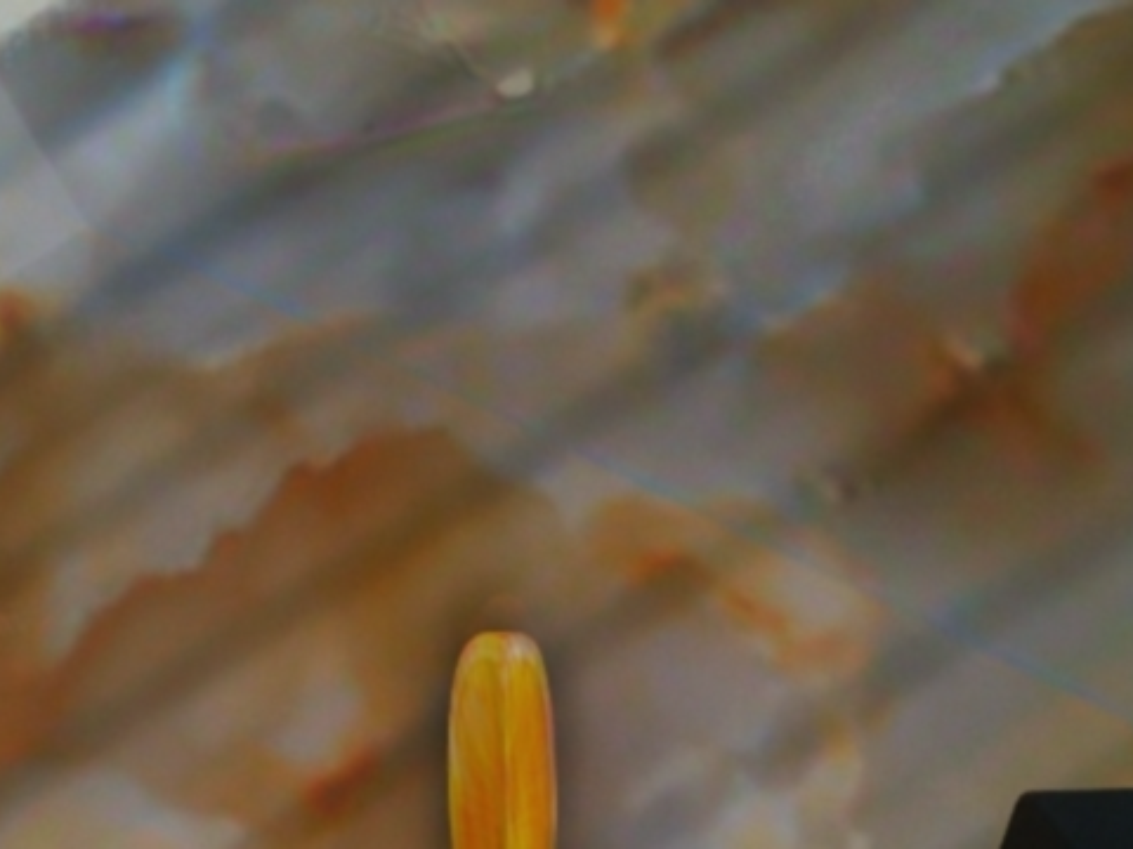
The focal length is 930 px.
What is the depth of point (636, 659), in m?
0.199
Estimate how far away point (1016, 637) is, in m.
0.196
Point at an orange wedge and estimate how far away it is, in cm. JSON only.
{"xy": [492, 722], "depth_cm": 17.4}
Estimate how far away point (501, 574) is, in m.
0.202
